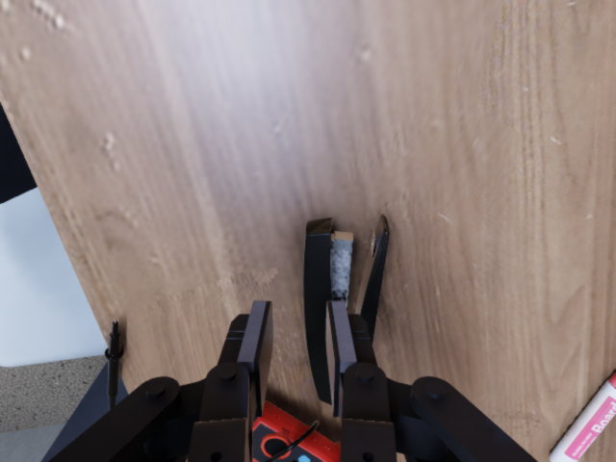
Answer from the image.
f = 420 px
Operator: Need depth of the pink marker at pixel (585, 432) from the camera.
Robot: 14.4 inches
Operator: what is distance of the spot at (28, 208) to the camera
Robot: 32.2 inches
Operator: Depth estimate for the spot at (77, 99), please.
Robot: 10.8 inches
Operator: How far does the spot at (569, 226) lie from the point of view of this shot?
Robot: 12.2 inches
Operator: Which sits further from the lens, the spot at (213, 252) or the spot at (470, 424)?
Robot: the spot at (213, 252)
Operator: Say whether the spot at (6, 392) is located less than 98 inches from the camera that shot this.
Robot: yes
Operator: Along the viewing direction, how far away is the spot at (22, 392)?
Robot: 57.3 inches
Operator: Can you estimate how far the pink marker at pixel (585, 432) is from the spot at (213, 252)?
Robot: 14.0 inches
